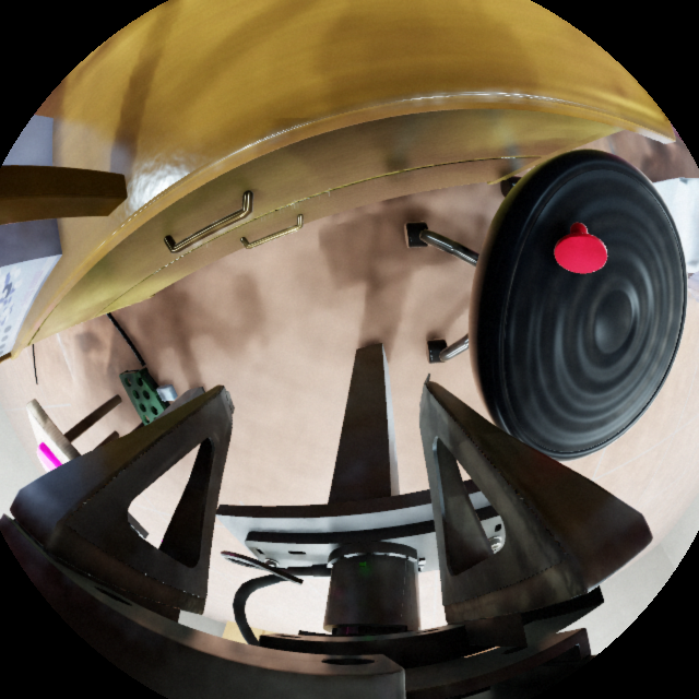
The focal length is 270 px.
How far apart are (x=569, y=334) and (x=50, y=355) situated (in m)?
1.564

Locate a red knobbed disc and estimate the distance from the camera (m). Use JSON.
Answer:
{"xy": [582, 253], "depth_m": 0.127}

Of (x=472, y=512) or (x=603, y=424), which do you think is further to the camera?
(x=603, y=424)

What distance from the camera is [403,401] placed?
558 millimetres

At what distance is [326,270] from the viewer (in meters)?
0.478

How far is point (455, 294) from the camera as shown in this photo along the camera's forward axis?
0.471m

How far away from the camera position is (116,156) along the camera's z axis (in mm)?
90

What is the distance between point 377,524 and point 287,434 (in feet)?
1.645

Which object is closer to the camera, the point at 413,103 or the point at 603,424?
the point at 413,103

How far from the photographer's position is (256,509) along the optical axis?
0.171 m

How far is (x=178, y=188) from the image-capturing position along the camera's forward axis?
10.0 centimetres

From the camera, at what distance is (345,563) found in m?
0.139

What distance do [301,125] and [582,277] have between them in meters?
0.228

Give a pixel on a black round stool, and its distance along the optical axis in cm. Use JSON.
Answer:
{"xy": [599, 379], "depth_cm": 19.1}

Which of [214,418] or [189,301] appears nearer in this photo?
[214,418]

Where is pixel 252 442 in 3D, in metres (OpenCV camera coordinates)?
(-0.249, 0.241, 0.641)

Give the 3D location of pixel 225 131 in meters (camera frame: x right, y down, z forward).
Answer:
(-0.058, -0.101, 0.088)

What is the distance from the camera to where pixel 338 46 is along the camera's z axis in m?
0.069

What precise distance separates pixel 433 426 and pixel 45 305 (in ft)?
1.017
